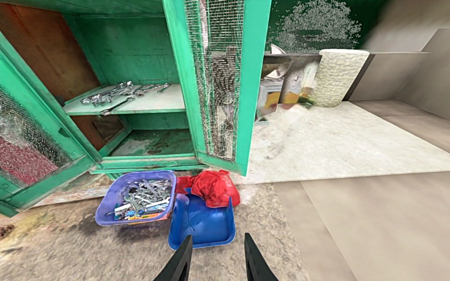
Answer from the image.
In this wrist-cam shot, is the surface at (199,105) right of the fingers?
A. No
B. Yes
A
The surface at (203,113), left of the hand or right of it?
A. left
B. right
A
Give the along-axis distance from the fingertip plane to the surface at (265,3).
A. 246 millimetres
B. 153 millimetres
A
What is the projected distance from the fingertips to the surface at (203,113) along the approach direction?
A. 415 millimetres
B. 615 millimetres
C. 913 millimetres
A
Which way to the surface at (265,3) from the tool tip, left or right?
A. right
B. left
A
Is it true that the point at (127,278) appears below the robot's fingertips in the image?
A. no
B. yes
B
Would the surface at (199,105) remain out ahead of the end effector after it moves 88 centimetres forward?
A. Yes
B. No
B
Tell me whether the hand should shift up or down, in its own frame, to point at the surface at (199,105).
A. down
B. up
B
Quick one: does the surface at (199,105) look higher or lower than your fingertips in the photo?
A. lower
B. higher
B
